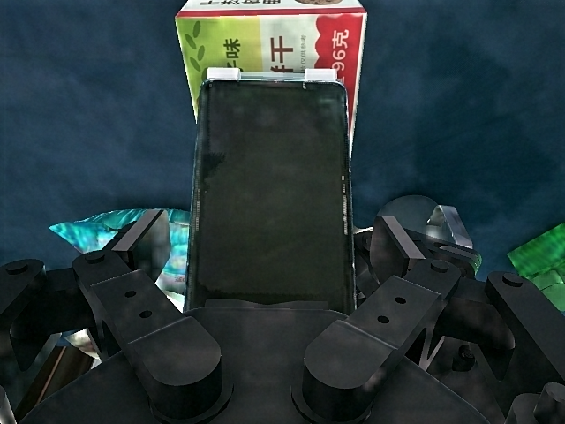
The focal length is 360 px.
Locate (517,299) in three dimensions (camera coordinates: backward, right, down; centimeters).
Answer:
(-9.2, 6.1, 2.3)

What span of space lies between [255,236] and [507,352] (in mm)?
100

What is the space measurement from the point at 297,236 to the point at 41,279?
9.7 cm

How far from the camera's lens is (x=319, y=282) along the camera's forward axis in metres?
0.156

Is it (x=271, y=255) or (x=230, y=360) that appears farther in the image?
(x=271, y=255)

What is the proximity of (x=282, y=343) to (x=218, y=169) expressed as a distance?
10.8cm

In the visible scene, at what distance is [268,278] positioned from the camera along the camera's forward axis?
0.156m

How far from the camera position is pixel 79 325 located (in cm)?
10.3

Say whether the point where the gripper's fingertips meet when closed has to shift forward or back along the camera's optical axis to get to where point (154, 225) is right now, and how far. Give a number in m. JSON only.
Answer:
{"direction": "back", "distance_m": 0.025}

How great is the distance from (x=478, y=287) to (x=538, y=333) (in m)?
0.026

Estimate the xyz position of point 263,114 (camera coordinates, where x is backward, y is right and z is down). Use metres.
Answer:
(-0.175, -0.009, -0.048)

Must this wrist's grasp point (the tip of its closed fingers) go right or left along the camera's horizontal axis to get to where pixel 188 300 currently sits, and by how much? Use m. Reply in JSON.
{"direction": "left", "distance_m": 0.036}

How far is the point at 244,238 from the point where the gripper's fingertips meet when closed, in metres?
0.014

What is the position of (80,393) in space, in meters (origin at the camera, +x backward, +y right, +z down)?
(-0.063, -0.036, 0.032)

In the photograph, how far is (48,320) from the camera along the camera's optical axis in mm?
100

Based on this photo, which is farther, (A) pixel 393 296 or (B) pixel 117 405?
(A) pixel 393 296

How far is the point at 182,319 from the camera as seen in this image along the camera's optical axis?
0.072 metres

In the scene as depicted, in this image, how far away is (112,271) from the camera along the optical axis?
9.8cm

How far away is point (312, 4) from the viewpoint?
0.617ft

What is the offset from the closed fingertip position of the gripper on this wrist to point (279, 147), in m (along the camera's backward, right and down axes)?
(-0.016, 0.003, -0.038)

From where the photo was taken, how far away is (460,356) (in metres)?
0.185

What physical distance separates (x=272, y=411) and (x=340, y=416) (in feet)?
0.038

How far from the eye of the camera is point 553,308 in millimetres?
89

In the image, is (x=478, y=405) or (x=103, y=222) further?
(x=103, y=222)

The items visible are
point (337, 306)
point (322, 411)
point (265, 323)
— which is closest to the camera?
point (322, 411)

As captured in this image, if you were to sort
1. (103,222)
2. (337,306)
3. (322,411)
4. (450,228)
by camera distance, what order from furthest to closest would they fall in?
(103,222)
(450,228)
(337,306)
(322,411)
